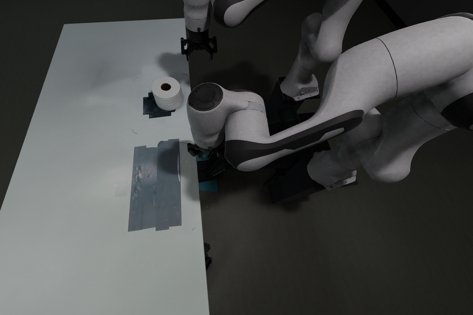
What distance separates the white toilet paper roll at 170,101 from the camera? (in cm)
90.1 centimeters
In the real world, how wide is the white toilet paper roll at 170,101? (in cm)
13.3 centimeters
